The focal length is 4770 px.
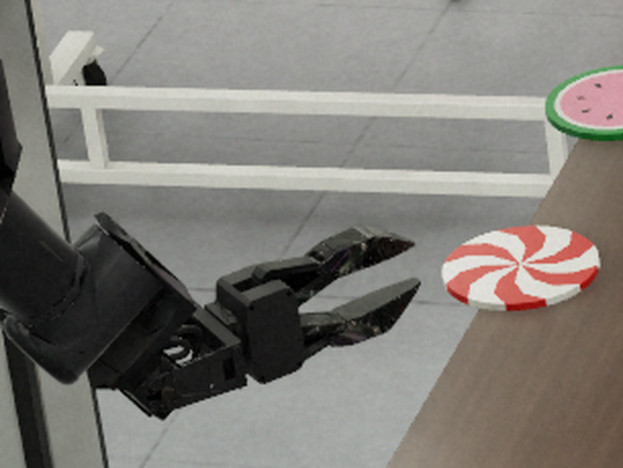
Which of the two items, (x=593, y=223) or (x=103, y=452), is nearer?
(x=593, y=223)

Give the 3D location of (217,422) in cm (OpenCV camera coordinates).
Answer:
(-11.1, 22.1, 562.4)

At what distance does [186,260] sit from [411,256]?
288mm

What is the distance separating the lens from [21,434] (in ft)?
14.020

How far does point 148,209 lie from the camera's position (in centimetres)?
611.7

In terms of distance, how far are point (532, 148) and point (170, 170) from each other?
0.491 meters

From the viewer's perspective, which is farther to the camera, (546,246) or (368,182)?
(368,182)

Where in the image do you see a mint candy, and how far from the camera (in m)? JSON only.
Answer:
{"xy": [519, 270], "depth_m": 3.980}

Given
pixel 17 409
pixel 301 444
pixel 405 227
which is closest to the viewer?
pixel 17 409

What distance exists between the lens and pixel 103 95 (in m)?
5.937

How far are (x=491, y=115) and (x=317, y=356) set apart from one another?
36.4 centimetres

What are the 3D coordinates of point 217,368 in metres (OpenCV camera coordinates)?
(-0.076, 0.108, 3.837)

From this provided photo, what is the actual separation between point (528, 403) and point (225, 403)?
1878 mm

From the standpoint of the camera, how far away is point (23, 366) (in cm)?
423.6

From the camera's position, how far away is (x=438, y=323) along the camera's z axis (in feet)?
18.908

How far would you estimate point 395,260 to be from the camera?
591.6 centimetres

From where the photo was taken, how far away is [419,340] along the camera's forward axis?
5734 mm

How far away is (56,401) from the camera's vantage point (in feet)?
14.110
